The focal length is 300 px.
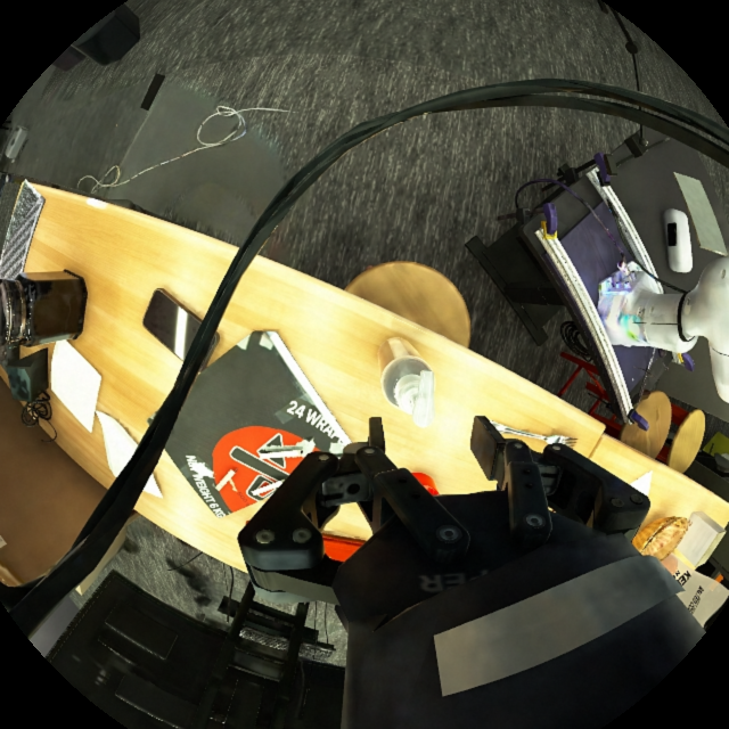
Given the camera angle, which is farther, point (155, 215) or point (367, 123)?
point (155, 215)

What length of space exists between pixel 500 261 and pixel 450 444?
1.062 m

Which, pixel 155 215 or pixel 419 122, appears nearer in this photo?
pixel 155 215

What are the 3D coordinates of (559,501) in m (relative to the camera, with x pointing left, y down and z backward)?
(-0.088, 0.062, -0.105)

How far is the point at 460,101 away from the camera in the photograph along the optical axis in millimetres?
70

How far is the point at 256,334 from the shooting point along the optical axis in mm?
382

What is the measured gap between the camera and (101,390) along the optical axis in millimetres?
413

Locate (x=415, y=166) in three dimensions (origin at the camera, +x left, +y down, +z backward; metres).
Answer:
(-0.240, -0.936, -1.191)

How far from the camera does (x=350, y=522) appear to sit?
17.71 inches

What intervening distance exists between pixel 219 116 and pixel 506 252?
1.699 meters

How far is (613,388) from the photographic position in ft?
1.892

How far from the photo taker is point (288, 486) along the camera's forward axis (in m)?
0.093

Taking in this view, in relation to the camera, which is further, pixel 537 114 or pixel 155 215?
pixel 537 114

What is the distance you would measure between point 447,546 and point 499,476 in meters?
0.076

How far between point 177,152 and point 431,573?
6.606 feet

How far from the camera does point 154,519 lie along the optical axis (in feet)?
1.558

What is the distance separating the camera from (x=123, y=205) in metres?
0.697
